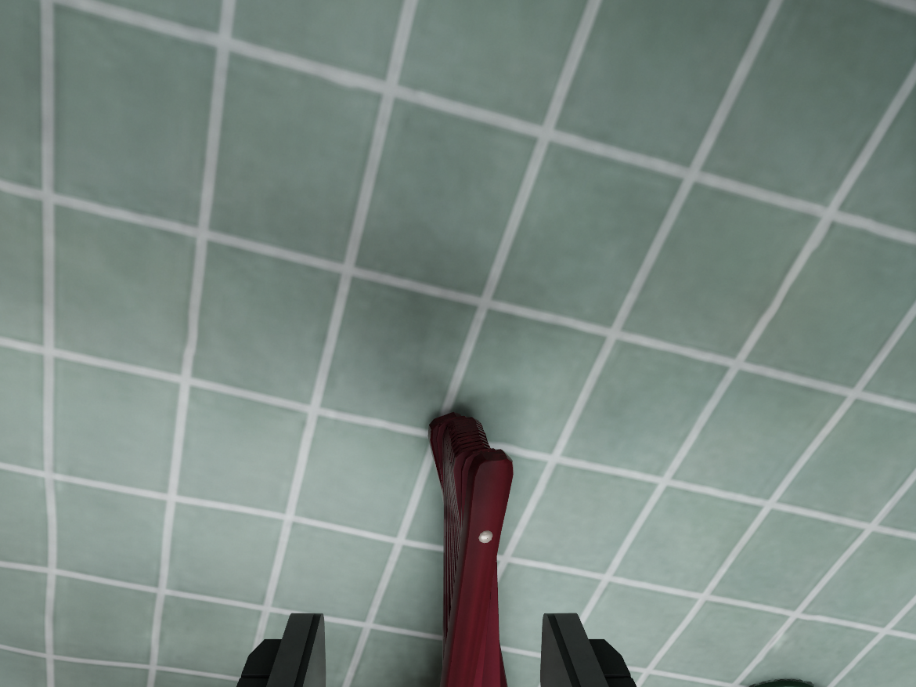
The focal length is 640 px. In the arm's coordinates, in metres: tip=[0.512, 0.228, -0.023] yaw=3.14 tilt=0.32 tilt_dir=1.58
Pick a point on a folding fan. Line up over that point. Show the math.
Folding fan: pixel (468, 475)
Spot straight below the gripper: (427, 447)
Offset right in the picture ≈ 0.010 m
Offset up in the picture ≈ 0.010 m (measured parallel to the ground, though from here the point appears below the landing spot)
Picture right, in the arm's axes = (cos(yaw), sin(yaw)) = (cos(3.14), sin(3.14)) = (-1.000, 0.002)
Picture up, in the arm's axes = (-sin(yaw), cos(yaw)) = (-0.002, -1.000)
Move = offset right · picture right + offset up · picture up = 0.010 · (-1.000, 0.002) + 0.010 · (-0.002, -1.000) = (-0.010, -0.010) m
New position = tip + move = (0.512, 0.228) + (-0.010, -0.010) = (0.502, 0.218) m
Length of the move = √((-0.010)² + (-0.010)²) = 0.014 m
Already lined up (within 0.02 m)? 0.014 < 0.02, so yes
